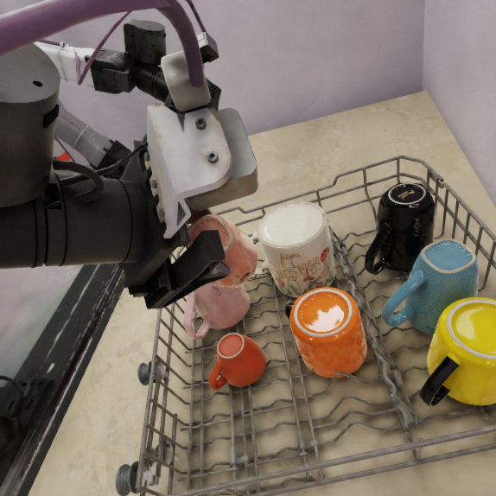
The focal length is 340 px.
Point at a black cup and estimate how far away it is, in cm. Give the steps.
Location: (394, 242)
Opposite edges: (393, 271), (416, 183)
Size in the image = √((416 − 393)² + (271 − 183)²) = 91 px
Real size ≈ 12.9 cm
Depth = focal length × real size ÷ size in the image = 340 × 12.9 ÷ 91 = 48.2 cm
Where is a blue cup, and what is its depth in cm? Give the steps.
Location: (429, 285)
Opposite edges: (413, 325), (467, 246)
Size in the image = √((467 − 413)² + (325 − 246)²) = 96 px
Real size ≈ 11.9 cm
Depth = focal length × real size ÷ size in the image = 340 × 11.9 ÷ 96 = 42.1 cm
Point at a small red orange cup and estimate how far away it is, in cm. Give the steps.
Location: (236, 367)
Opposite edges: (234, 385), (246, 336)
Size in the image = √((246 − 234)² + (385 − 336)²) = 50 px
Real size ≈ 6.9 cm
Depth = focal length × real size ÷ size in the image = 340 × 6.9 ÷ 50 = 46.9 cm
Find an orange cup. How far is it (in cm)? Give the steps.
Location: (342, 339)
Opposite edges: (296, 344), (361, 321)
Size in the image = √((361 − 296)² + (344 − 321)²) = 69 px
Real size ≈ 8.3 cm
Depth = focal length × real size ÷ size in the image = 340 × 8.3 ÷ 69 = 40.9 cm
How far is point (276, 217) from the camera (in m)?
0.505
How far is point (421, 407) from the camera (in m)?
0.392
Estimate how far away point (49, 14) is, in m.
0.077
